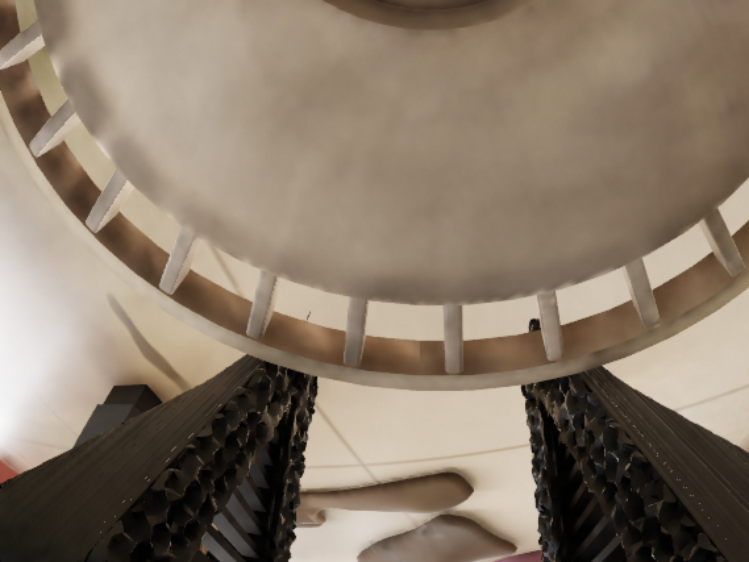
How long is a straight line from the fingertips to the grey-brown slab @ x=454, y=544? Tell me briefly. Answer: Around 304 mm, I'd say.
Relative to my gripper, is point x=300, y=291 on the left or the right? Tell me briefly. Answer: I'm going with left.
Forward distance along the approach axis, fingertips to point x=300, y=291? Tell me briefly. Answer: Point x=300, y=291: 68 mm.
how far left or right do the fingers have to go to be in line with point x=28, y=262
Tell me briefly. Answer: That's 232 mm to the left.
In 3D, how far are the fingertips from point x=46, y=246? Tell me briefly. Answer: 217 mm in a straight line.
Ignoring left-right and up-down, how far ahead of the fingers along the tool axis is point x=28, y=262? Tell me briefly. Answer: Point x=28, y=262 is 72 mm ahead.
